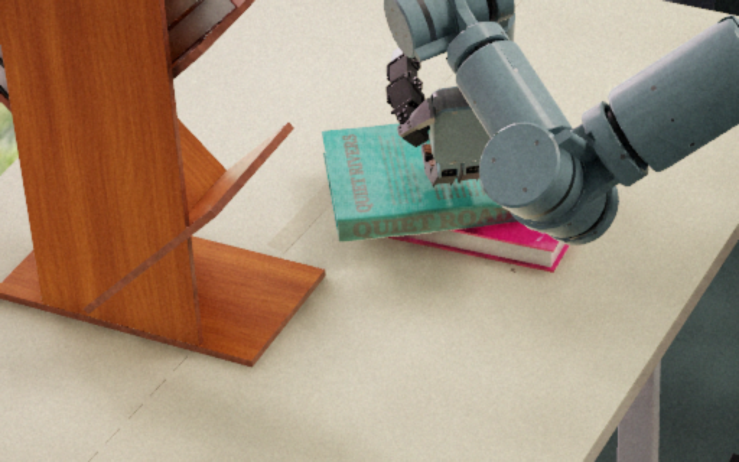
> Quick one: depth of the wooden bookshelf at x=130, y=175? [cm] Roughly is fine. Spell it out.
Two hundred forty-five centimetres.
> Quick one: depth of the spot at pixel x=667, y=456? [cm] Roughly is fine. Spell it out.
Three hundred sixty centimetres.
> Quick one: depth of the spot at pixel x=693, y=23? [cm] Roughly is fine. Spell it out.
Three hundred one centimetres.
> Quick one: depth of the spot at pixel x=481, y=374? [cm] Roughly is fine. Spell it out.
Two hundred fifty centimetres.
